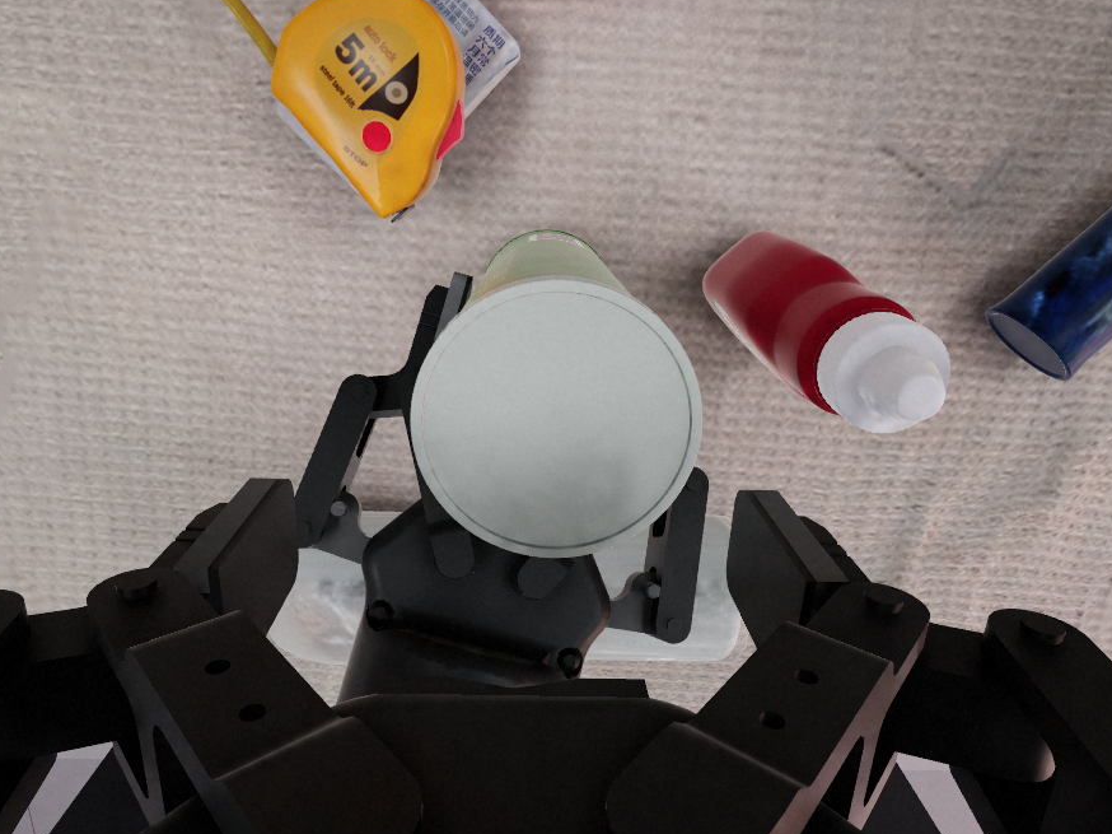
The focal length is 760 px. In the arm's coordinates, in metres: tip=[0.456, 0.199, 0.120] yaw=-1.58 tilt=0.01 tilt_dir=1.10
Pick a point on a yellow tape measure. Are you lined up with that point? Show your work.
Yellow tape measure: pixel (398, 130)
Going straight down, the gripper lands at: (517, 461)
Error right in the picture ≈ -0.049 m
Error up in the picture ≈ 0.080 m
Picture right, in the arm's axes = (cos(yaw), sin(yaw)) = (cos(-1.58), sin(-1.58)) = (-0.009, -1.000)
Picture up, in the arm's axes = (-sin(yaw), cos(yaw)) = (1.000, -0.009)
Move = error right · picture right + error up · picture up = -0.049 · (-0.009, -1.000) + 0.080 · (1.000, -0.009) = (0.080, 0.048) m
Goal = tip + move = (0.456, 0.199) + (0.080, 0.048) = (0.536, 0.247) m
Distance to move = √(0.080² + 0.048²) = 0.093 m
Lined up (within 0.02 m)? 0.093 ≥ 0.02, so no
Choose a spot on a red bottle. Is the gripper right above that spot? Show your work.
Red bottle: pixel (802, 287)
Going straight down, the gripper lands at: (517, 461)
Error right in the picture ≈ 0.103 m
Error up in the picture ≈ 0.029 m
Picture right, in the arm's axes = (cos(yaw), sin(yaw)) = (cos(-1.58), sin(-1.58)) = (-0.009, -1.000)
Picture up, in the arm's axes = (-sin(yaw), cos(yaw)) = (1.000, -0.009)
Move = error right · picture right + error up · picture up = 0.103 · (-0.009, -1.000) + 0.029 · (1.000, -0.009) = (0.028, -0.103) m
Goal = tip + move = (0.456, 0.199) + (0.028, -0.103) = (0.484, 0.096) m
Distance to move = √(0.028² + (-0.103)²) = 0.107 m
Lined up (within 0.02 m)? 0.107 ≥ 0.02, so no
